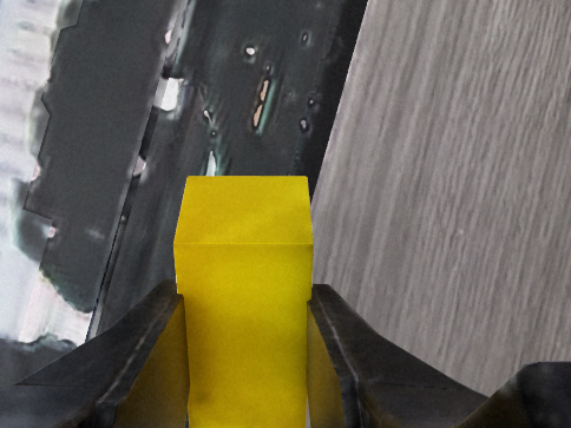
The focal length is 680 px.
The spot at x=471, y=94 and the yellow block at x=249, y=270: which one is nearer to the camera?
Answer:
The yellow block at x=249, y=270
camera to the spot at x=335, y=364 distance pls
Answer:
9.4 cm
The spot at x=471, y=94 from the yellow block at x=249, y=270, distance?
Answer:
16.3 cm
